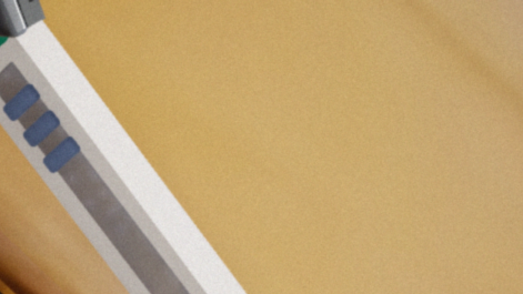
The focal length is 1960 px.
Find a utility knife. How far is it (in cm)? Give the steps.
Location: (77, 115)
Edges: (101, 255), (175, 199)
Size in pixels = √((175 - 101)² + (255 - 199)²) = 93 px
Actual size ≈ 2.0 cm
Depth = focal length × actual size / size in pixels = 1960 × 2.0 / 93 = 42.2 cm
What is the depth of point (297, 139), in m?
0.450
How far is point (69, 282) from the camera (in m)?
0.420
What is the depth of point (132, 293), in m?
0.419
